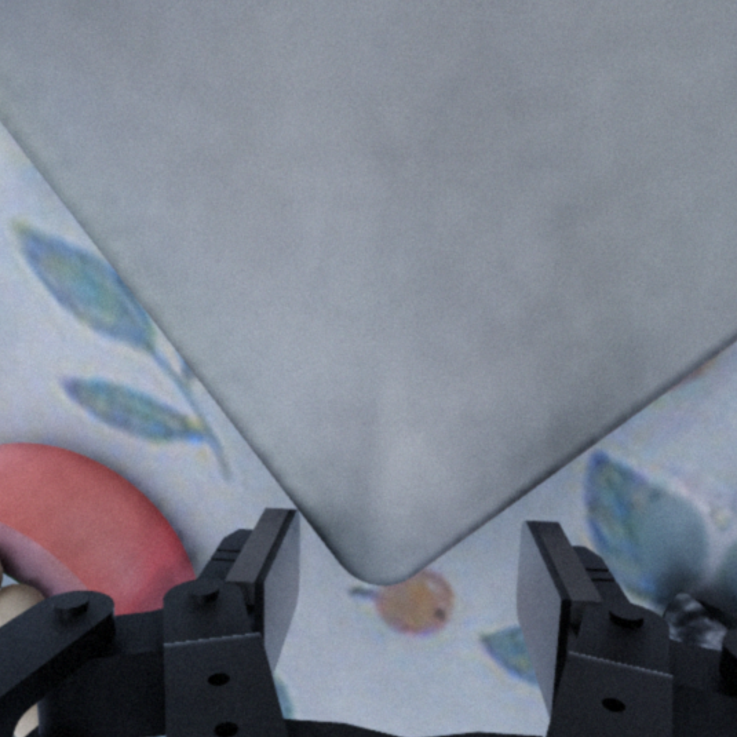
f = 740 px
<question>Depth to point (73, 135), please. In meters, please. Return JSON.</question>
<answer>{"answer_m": 0.157}</answer>
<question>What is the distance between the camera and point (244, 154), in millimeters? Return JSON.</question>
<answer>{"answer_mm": 144}</answer>
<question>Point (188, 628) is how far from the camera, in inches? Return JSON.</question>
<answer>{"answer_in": 4.0}</answer>
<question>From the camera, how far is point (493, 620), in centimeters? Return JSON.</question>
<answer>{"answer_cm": 21.4}</answer>
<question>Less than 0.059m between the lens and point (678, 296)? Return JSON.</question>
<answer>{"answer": false}</answer>
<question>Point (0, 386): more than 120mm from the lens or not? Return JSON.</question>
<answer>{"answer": true}</answer>
